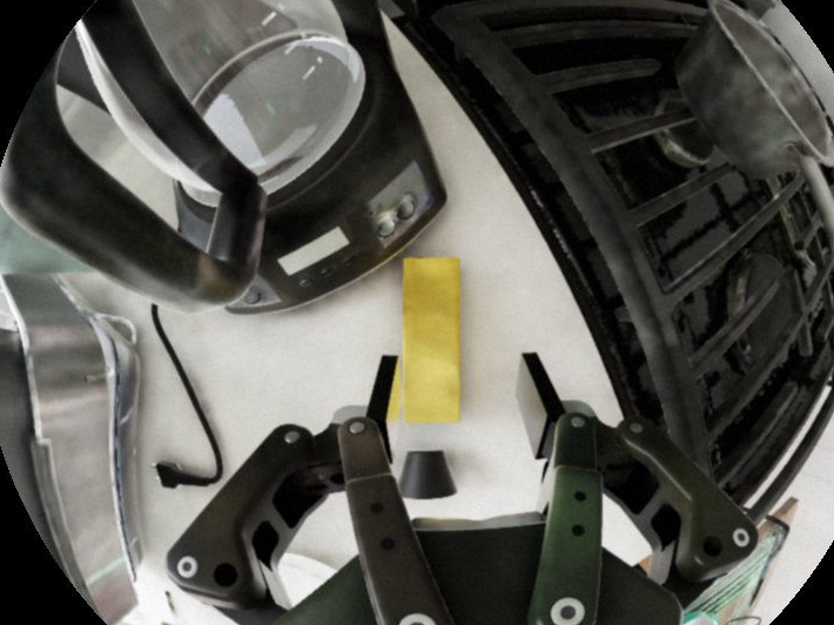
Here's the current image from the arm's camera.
Q1. I need to center on the yellow block seen at 430,297. Shift left or right? Tell me briefly.
A1. Confirmed: left.

Q2. How far ahead, along the approach direction, is the yellow block seen at 430,297 from the gripper fingers (inches)? Tell me briefly.
A2. 1.3 in.

Q3. How far back from the lens is the saucepan without lid seen at 761,154 (inches)? Answer in a sentence.
A3. Its depth is about 4.6 in.

